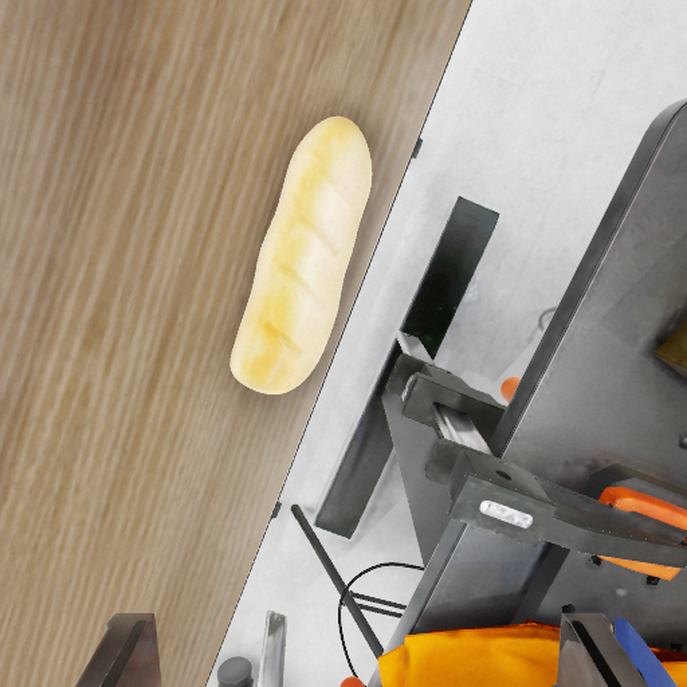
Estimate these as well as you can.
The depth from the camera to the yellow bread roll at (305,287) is 19 cm.
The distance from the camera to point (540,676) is 22 cm.
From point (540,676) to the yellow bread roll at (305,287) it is 18 cm.
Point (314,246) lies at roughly 19 cm from the camera.
